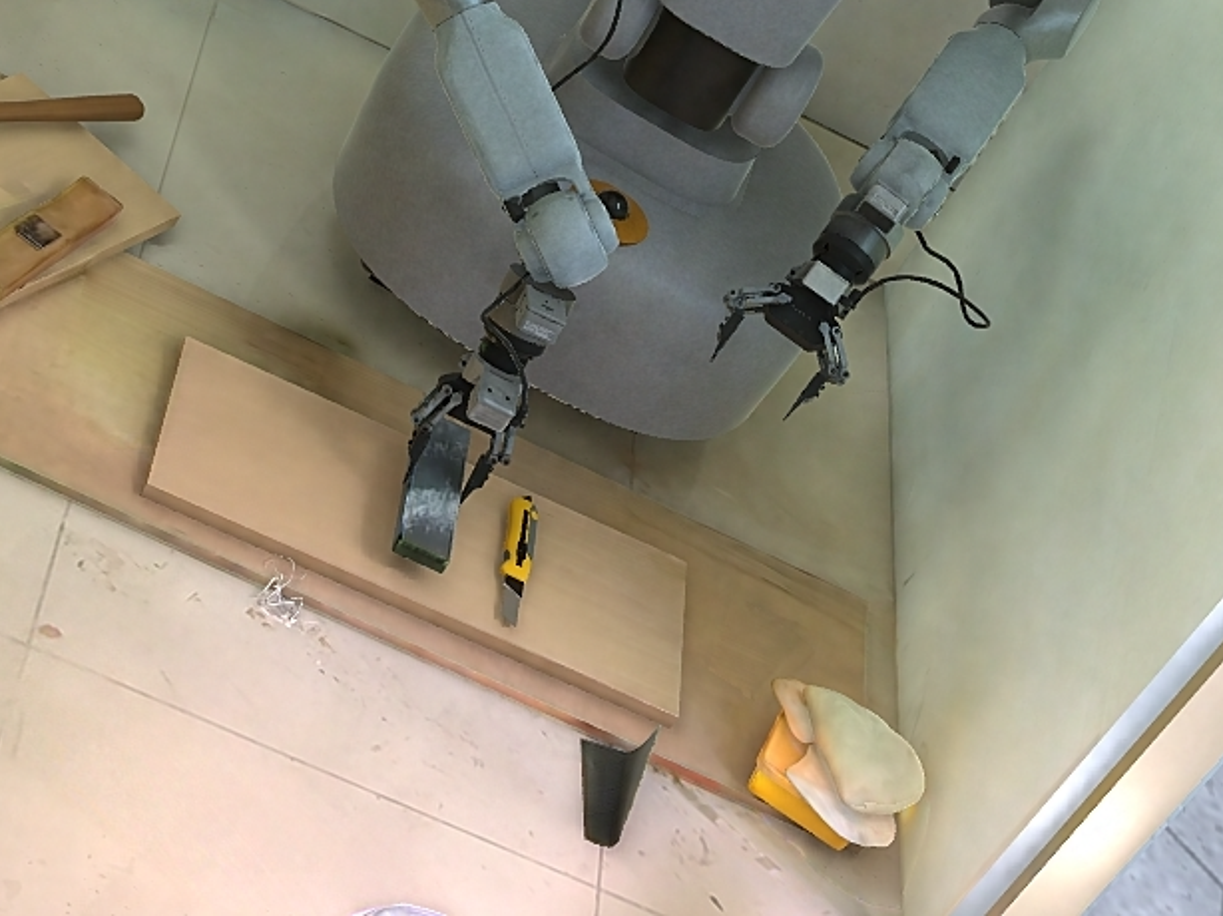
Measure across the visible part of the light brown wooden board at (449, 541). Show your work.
True span ≈ 59.8 cm
Opposite edges: (161, 415), (682, 644)
Span in the image = sqrt((682 - 161)^2 + (644 - 415)^2) = 569 px
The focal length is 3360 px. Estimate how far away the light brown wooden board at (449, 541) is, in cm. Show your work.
Distance from the camera = focal length * true span / span in the image = 3360 * 59.8 / 569 = 353.1 cm
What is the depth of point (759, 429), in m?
3.946
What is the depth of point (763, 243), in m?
3.681
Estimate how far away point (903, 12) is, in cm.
409.3
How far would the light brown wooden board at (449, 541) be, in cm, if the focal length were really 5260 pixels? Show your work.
Distance from the camera = focal length * true span / span in the image = 5260 * 59.8 / 569 = 552.8 cm
